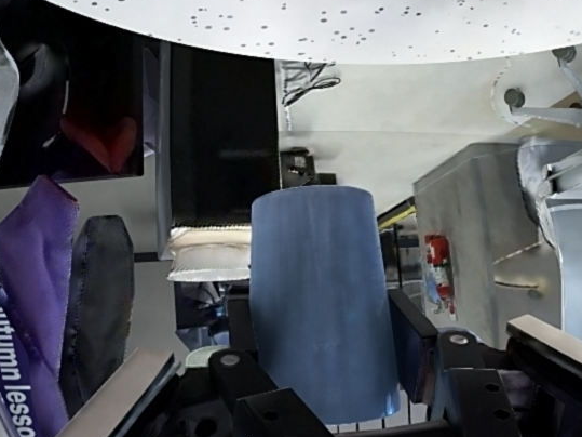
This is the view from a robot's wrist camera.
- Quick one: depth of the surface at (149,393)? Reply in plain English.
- The surface at (149,393) sits 4.0in from the camera.
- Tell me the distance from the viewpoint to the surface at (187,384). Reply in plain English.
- The estimated depth of the surface at (187,384) from the camera is 4.7in.
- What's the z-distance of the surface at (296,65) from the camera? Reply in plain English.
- The camera is separated from the surface at (296,65) by 59.5in.
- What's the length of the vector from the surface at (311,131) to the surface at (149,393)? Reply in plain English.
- Measured point to point, the surface at (311,131) and the surface at (149,393) are 79.4in apart.
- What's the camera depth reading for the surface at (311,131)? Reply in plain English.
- The surface at (311,131) appears at a camera distance of 81.9in.
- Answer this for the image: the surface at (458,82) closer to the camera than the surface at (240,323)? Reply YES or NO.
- NO
